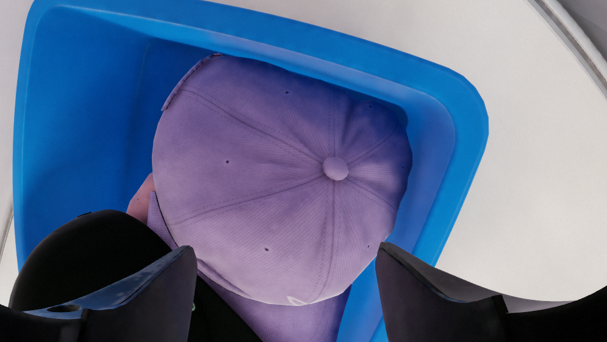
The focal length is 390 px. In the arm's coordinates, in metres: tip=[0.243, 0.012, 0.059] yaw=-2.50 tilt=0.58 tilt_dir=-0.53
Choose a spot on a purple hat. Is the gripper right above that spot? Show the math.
Purple hat: pixel (293, 228)
Spot straight below the gripper: (310, 207)
Offset right in the picture: about -0.007 m
Offset up in the picture: about -0.007 m
Picture right, in the arm's axes = (cos(yaw), sin(yaw)) = (cos(-2.50), sin(-2.50)) = (-0.801, -0.598)
Picture up, in the arm's axes = (-sin(yaw), cos(yaw)) = (0.598, -0.801)
Move = offset right * picture right + offset up * picture up = -0.007 * (-0.801, -0.598) + (-0.007) * (0.598, -0.801) = (0.001, 0.010) m
Goal = tip + move = (0.243, 0.012) + (0.001, 0.010) = (0.244, 0.022) m
Length of the move = sqrt(0.001^2 + 0.010^2) = 0.010 m
Lined up (within 0.02 m)? 0.010 < 0.02, so yes
